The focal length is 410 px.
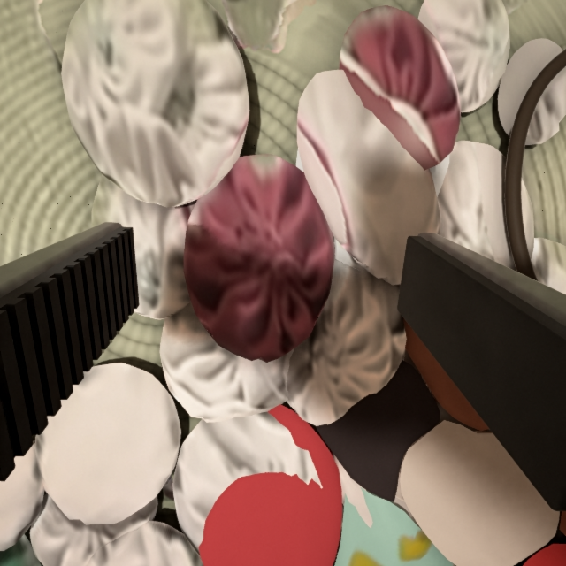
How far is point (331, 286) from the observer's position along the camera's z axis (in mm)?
153

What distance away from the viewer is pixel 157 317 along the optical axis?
0.492ft

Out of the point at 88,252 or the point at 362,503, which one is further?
the point at 362,503

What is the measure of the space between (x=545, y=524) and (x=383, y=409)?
0.07 meters

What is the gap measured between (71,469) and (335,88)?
16.5 centimetres

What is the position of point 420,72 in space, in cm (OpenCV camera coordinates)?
(4.9, -7.5, 14.5)

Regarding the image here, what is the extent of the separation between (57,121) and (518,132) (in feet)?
0.57

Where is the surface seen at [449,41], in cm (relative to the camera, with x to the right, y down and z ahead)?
(6.3, -9.2, 15.4)

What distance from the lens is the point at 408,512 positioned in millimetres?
154

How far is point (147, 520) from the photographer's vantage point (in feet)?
0.50

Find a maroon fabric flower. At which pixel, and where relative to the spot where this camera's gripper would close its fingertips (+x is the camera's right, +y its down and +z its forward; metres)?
[247, 226], offset (-0.009, -0.013, 0.029)

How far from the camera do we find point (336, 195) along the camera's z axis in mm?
142

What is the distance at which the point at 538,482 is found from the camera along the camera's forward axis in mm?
52

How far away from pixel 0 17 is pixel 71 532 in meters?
0.20

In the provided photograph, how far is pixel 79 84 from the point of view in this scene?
138 millimetres

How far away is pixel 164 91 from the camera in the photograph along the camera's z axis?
0.14 meters

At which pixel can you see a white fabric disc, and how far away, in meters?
(86, 441), 0.146 meters
